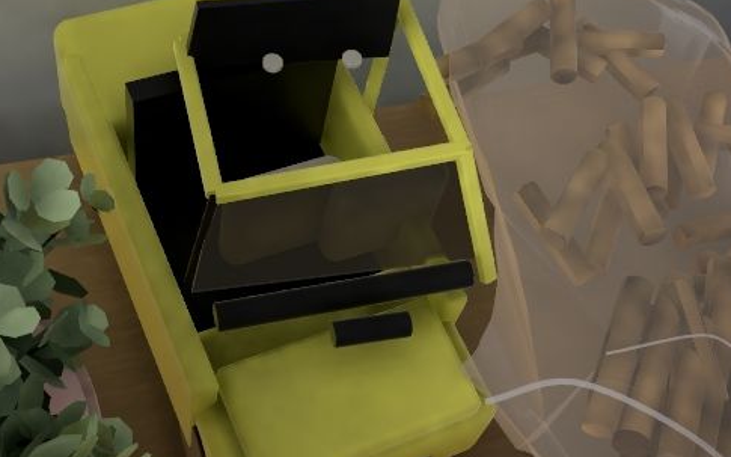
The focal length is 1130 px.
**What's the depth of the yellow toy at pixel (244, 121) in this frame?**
383 mm

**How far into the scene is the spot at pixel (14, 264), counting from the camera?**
231 mm

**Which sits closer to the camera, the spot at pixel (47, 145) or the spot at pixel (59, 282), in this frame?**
The spot at pixel (59, 282)

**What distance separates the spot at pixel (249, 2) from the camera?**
340 mm

